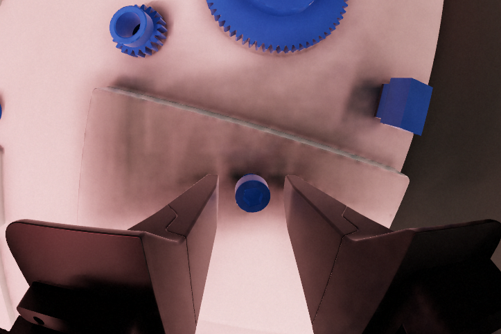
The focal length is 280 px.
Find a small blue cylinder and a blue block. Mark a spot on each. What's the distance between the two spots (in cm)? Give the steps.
Small blue cylinder: at (252, 196), depth ≈ 10.7 cm
Blue block: at (400, 93), depth ≈ 9.8 cm
Difference across the image ≈ 7.3 cm
Depth difference = 10.7 - 9.8 = 0.9 cm
Straight-line distance = √(difference across the image² + depth difference²) = √(7.3² + 0.9²) = 7.4 cm
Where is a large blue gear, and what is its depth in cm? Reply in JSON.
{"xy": [280, 12], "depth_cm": 9.5}
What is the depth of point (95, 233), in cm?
3.7
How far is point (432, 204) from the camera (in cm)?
14.1
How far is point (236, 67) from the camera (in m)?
0.12
